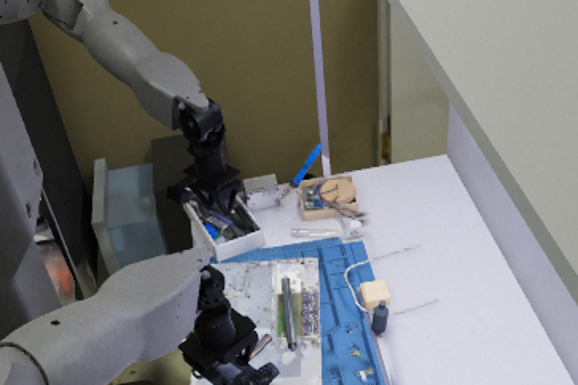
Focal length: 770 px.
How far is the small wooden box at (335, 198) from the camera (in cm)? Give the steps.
Real span ≈ 12.1 cm
Edge pixels: (301, 202), (356, 196)
Span in pixels = √((356 - 301)² + (202 - 196)²) = 55 px
Distance = focal length · real span / span in pixels = 770 · 12.1 / 55 = 169.4 cm
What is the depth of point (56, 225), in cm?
222.0
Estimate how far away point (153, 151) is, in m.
2.603
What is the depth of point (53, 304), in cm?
150.2
